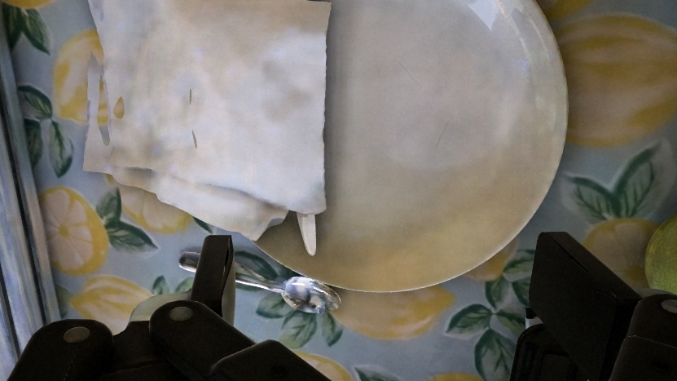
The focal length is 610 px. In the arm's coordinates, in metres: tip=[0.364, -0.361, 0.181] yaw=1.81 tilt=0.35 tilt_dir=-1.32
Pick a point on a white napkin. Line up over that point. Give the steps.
White napkin: pixel (248, 110)
Spot straight below the gripper: (443, 100)
Offset right in the image ≈ -0.111 m
Offset up in the image ≈ -0.007 m
Image right, in the arm's axes = (cos(yaw), sin(yaw)) = (cos(1.81), sin(1.81)) = (-0.237, 0.972)
Image up, in the arm's axes = (-sin(yaw), cos(yaw)) = (-0.972, -0.237)
Move = offset right × image right + offset up × image up = -0.111 × (-0.237, 0.972) + (-0.007) × (-0.972, -0.237) = (0.033, -0.106) m
Goal = tip + move = (0.364, -0.361) + (0.033, -0.106) = (0.397, -0.467) m
Length of the move = √(0.033² + (-0.106)²) = 0.111 m
Already lined up (within 0.02 m)? 0.111 ≥ 0.02, so no
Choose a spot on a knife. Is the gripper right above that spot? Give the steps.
Knife: pixel (308, 227)
Spot straight below the gripper: (443, 100)
Offset right in the image ≈ -0.076 m
Offset up in the image ≈ -0.083 m
Image right, in the arm's axes = (cos(yaw), sin(yaw)) = (cos(1.81), sin(1.81)) = (-0.237, 0.972)
Image up, in the arm's axes = (-sin(yaw), cos(yaw)) = (-0.972, -0.237)
Move = offset right × image right + offset up × image up = -0.076 × (-0.237, 0.972) + (-0.083) × (-0.972, -0.237) = (0.099, -0.054) m
Goal = tip + move = (0.364, -0.361) + (0.099, -0.054) = (0.463, -0.415) m
Length of the move = √(0.099² + (-0.054)²) = 0.113 m
Lined up (within 0.02 m)? 0.113 ≥ 0.02, so no
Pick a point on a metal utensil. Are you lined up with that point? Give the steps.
Metal utensil: pixel (294, 292)
Spot straight below the gripper: (443, 100)
Offset right in the image ≈ -0.092 m
Offset up in the image ≈ -0.145 m
Image right, in the arm's axes = (cos(yaw), sin(yaw)) = (cos(1.81), sin(1.81)) = (-0.237, 0.972)
Image up, in the arm's axes = (-sin(yaw), cos(yaw)) = (-0.972, -0.237)
Move = offset right × image right + offset up × image up = -0.092 × (-0.237, 0.972) + (-0.145) × (-0.972, -0.237) = (0.163, -0.055) m
Goal = tip + move = (0.364, -0.361) + (0.163, -0.055) = (0.527, -0.416) m
Length of the move = √(0.163² + (-0.055)²) = 0.172 m
Lined up (within 0.02 m)? 0.172 ≥ 0.02, so no
